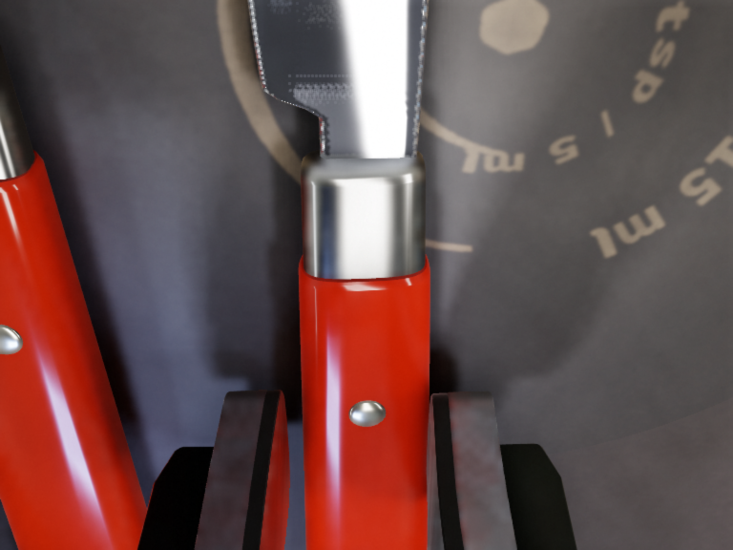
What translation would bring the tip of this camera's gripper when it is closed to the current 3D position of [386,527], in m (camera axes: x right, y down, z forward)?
(0.004, 0.014, 0.008)

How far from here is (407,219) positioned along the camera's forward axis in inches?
3.57

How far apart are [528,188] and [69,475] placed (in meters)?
0.07

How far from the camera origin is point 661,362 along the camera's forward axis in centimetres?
11.3

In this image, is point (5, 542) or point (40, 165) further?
point (5, 542)

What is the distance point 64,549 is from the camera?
121 millimetres

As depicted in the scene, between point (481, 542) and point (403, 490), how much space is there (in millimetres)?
29

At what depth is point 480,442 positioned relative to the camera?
98mm

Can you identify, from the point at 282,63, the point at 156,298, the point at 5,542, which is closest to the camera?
the point at 282,63

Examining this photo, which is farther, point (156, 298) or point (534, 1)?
point (156, 298)

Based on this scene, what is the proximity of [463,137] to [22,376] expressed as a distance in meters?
0.06

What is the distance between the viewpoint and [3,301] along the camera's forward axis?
0.09 meters

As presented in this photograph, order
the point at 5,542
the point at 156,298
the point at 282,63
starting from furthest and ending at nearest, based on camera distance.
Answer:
the point at 5,542 → the point at 156,298 → the point at 282,63

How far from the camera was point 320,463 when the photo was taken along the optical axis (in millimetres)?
112

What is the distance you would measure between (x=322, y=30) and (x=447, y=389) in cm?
5.4

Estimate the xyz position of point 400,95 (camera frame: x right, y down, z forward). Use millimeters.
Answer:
(3, -17, 84)

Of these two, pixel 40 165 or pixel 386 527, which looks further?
pixel 386 527

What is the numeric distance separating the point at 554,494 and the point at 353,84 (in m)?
0.05

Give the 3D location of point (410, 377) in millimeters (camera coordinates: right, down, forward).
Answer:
(5, 12, 103)

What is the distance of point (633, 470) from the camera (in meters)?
0.13

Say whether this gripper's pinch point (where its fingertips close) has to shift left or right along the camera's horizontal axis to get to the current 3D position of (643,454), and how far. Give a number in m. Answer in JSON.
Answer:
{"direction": "right", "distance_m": 0.041}

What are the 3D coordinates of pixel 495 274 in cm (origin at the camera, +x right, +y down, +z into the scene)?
(1.5, 0.0, 10.4)

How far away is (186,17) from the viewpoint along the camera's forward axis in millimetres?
84

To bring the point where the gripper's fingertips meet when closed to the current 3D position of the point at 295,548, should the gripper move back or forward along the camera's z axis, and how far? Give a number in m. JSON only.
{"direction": "forward", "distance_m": 0.025}

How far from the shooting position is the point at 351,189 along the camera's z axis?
0.288 ft

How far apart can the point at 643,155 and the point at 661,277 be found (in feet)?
0.06

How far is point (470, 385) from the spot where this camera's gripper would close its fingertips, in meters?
0.02
